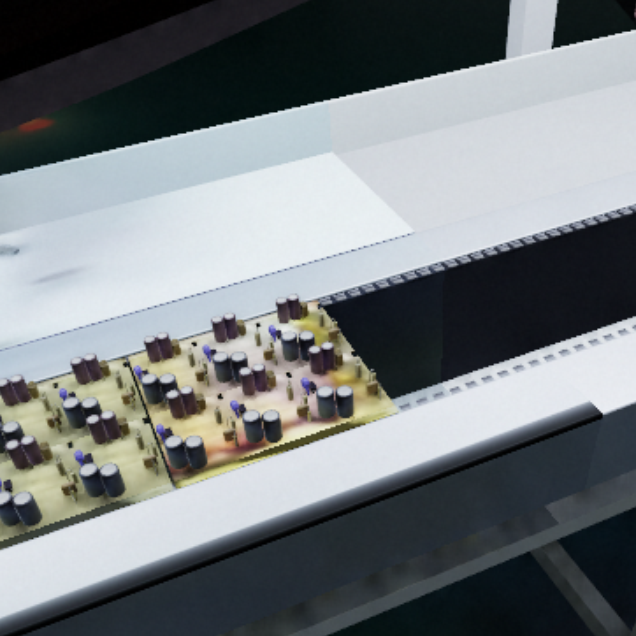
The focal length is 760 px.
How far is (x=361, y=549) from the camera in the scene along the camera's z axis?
1.516 feet

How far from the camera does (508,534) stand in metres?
0.57

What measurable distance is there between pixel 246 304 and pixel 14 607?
11.50 inches

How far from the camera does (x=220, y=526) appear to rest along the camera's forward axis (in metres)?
0.43

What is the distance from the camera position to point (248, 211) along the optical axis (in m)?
0.73

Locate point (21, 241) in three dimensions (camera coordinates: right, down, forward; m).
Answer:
(-0.272, -0.066, 0.722)

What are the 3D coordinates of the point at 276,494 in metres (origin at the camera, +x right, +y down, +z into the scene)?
(-0.025, 0.107, 0.449)

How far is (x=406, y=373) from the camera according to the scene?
0.69 meters

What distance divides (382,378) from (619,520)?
0.95 meters

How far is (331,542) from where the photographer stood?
446mm

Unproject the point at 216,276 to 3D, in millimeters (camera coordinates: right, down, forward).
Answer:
(-84, -31, 648)

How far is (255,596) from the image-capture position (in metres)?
0.45

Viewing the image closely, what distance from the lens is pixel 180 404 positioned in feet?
1.66

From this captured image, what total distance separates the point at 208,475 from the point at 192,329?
15.5 cm

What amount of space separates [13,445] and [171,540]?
127 millimetres

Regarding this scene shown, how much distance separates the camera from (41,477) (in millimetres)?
479
